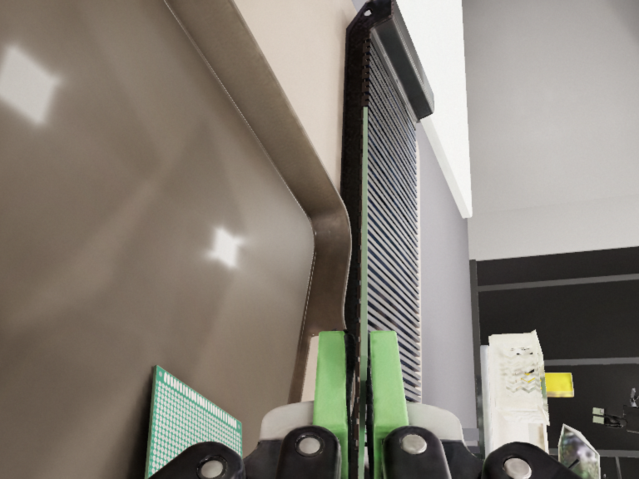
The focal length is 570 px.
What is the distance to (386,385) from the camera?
0.132 metres

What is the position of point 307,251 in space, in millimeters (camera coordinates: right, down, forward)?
(-9, 9, 427)

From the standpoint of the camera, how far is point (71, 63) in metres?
0.232

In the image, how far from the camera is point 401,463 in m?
0.108

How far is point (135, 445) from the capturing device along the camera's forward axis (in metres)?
0.241

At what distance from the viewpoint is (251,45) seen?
32.7 centimetres

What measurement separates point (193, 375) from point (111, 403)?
5.6cm

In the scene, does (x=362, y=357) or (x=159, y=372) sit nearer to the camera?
(x=362, y=357)

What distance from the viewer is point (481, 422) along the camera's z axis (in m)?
1.534

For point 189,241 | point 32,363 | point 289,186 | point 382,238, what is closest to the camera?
point 32,363

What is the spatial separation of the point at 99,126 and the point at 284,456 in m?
0.182

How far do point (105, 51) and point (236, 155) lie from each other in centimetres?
11.0

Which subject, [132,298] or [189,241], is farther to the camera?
[189,241]

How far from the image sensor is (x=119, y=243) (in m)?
0.246

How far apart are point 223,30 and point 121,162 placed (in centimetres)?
10.9

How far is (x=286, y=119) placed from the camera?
369 millimetres

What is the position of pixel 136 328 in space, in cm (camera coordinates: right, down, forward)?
(-8.0, 3.9, 25.0)
